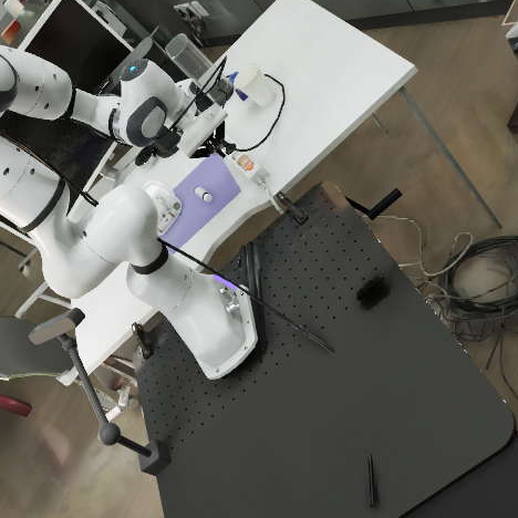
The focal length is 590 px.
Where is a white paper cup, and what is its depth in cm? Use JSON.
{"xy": [254, 83], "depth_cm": 166.0}
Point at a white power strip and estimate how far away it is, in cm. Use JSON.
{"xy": [260, 176], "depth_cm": 154.7}
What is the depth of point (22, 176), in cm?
95.0
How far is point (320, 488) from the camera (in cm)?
98.5
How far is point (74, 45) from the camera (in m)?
1.850
